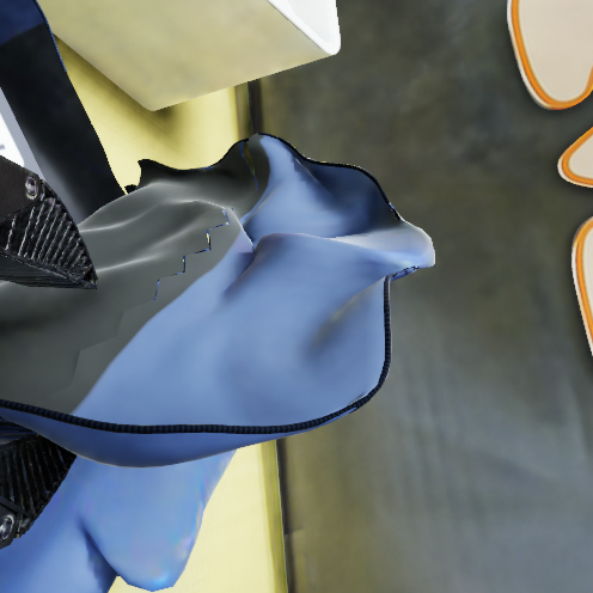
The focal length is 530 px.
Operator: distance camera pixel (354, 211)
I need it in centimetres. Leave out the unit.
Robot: 28.4
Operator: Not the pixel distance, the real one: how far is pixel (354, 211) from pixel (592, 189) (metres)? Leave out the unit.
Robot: 0.274
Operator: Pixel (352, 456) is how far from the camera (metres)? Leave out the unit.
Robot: 0.533
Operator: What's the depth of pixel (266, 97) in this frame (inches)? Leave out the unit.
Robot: 27.6
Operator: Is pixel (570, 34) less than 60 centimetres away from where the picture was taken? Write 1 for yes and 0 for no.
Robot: 1
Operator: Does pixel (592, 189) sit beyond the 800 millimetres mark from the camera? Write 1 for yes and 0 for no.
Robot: 0
